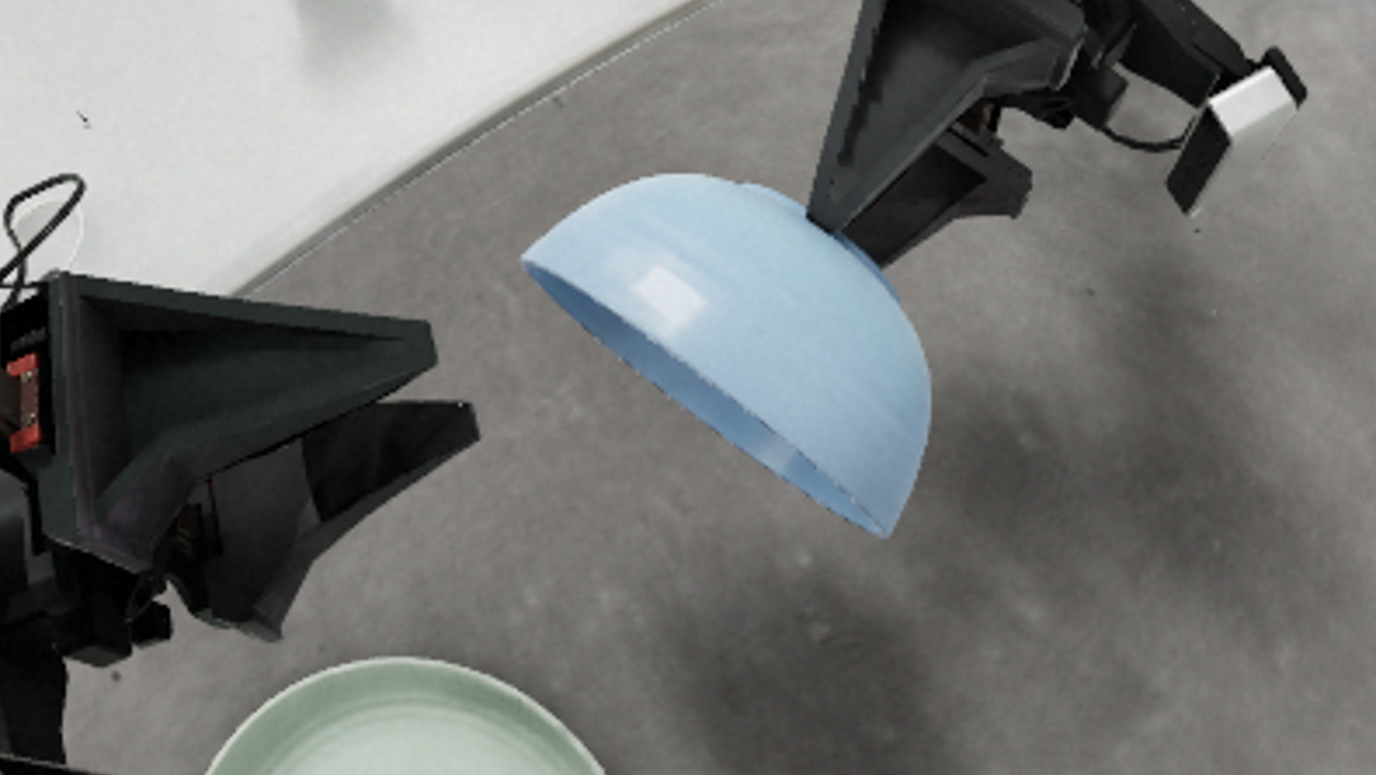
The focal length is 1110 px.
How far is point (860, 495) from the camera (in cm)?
28.1
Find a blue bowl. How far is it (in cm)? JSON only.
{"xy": [752, 255], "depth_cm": 26.5}
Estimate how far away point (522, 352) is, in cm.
48.2
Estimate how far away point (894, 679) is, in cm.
45.0
